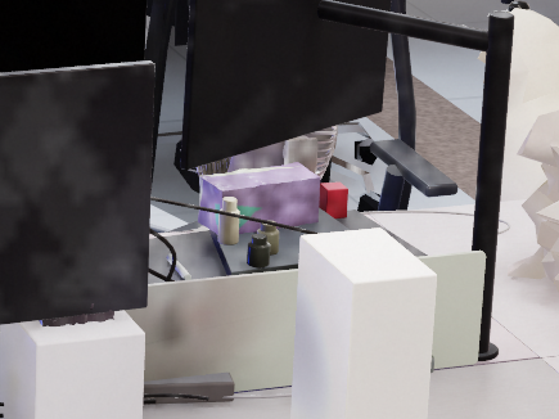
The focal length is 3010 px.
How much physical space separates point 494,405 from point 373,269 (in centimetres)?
58.2

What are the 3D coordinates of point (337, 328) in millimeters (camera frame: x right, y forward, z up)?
(65, 3409, -134)

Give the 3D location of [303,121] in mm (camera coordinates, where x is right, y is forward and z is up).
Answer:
(33, 4099, 120)

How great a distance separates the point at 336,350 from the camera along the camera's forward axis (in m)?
3.418

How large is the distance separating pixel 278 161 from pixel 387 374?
0.839 metres

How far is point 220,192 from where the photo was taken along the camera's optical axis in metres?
4.041

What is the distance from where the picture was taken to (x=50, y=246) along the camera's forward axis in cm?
361.1

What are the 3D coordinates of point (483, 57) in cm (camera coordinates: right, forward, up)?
(33.8, 497.9, 25.2)

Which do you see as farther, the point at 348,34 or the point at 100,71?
the point at 348,34

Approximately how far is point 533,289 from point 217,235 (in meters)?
0.521

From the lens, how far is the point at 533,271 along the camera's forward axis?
14.291ft

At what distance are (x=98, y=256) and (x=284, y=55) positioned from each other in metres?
0.519

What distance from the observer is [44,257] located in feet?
11.853

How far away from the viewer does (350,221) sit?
4.194 metres

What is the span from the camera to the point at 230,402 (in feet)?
12.750

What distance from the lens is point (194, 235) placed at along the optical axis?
13.488ft

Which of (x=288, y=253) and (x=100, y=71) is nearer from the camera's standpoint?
(x=100, y=71)

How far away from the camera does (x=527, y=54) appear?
4.976 meters

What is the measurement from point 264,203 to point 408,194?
1.076 meters

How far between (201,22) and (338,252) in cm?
55.6
